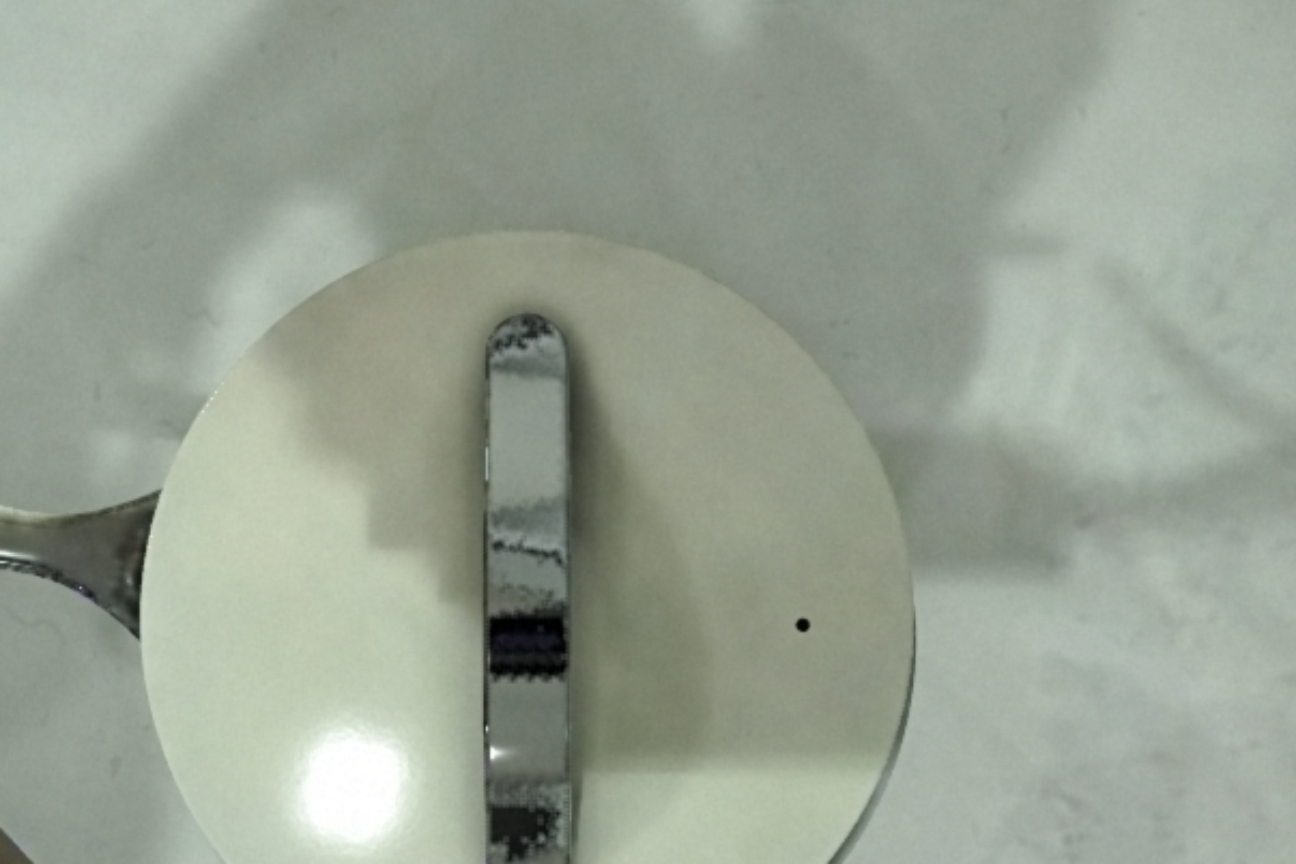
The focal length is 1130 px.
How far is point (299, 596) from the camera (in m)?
0.307
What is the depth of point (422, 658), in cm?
30.6
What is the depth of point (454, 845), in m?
0.305
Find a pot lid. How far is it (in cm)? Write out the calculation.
Position in the image: (402, 484)
Opposite edges: (140, 618), (913, 618)
Apparent size = 913 - 140 = 773 px
Actual size ≈ 21.0 cm
Depth = focal length * actual size / apparent size = 1130 * 21.0 / 773 = 30.7 cm
